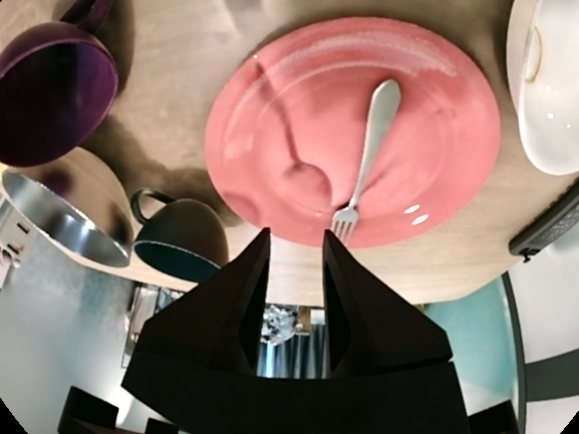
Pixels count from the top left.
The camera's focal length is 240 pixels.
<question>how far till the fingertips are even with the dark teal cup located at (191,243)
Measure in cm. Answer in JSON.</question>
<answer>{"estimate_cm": 4.2}</answer>
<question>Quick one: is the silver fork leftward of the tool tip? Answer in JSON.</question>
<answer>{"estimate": false}</answer>
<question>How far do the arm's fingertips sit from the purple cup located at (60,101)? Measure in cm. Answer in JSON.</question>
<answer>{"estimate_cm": 20.6}</answer>
